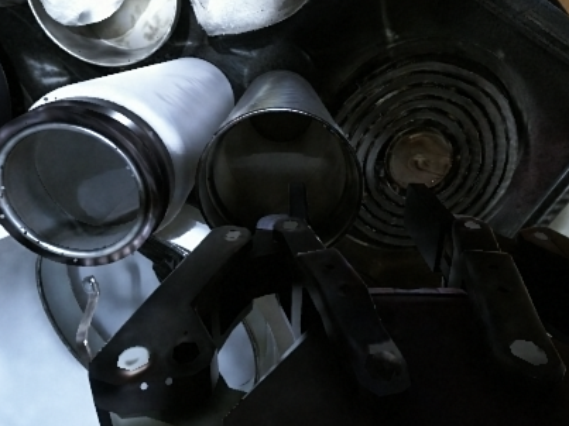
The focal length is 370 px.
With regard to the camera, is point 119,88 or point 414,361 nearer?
point 414,361

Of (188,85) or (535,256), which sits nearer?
(535,256)

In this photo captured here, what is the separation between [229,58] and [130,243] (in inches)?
8.87

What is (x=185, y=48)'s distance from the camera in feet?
1.04

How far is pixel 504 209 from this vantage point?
0.39 m

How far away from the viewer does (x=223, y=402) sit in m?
0.08

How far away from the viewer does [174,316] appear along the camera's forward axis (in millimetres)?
85

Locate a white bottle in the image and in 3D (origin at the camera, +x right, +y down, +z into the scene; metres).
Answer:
(116,161), at (-0.109, -0.035, 0.240)

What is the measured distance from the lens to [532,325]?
0.08 metres

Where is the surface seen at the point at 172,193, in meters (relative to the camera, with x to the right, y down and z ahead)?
(-0.048, -0.010, 0.162)

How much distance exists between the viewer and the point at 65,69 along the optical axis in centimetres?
32.4

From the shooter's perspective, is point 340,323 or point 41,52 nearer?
point 340,323

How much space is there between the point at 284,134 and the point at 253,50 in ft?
0.27

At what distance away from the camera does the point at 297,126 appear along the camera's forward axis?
0.34m

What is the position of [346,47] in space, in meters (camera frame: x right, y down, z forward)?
(0.057, -0.152, 0.316)

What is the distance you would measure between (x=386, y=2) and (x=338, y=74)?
0.242 ft

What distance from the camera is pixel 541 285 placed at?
0.12m

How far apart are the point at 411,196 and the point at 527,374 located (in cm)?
9.6
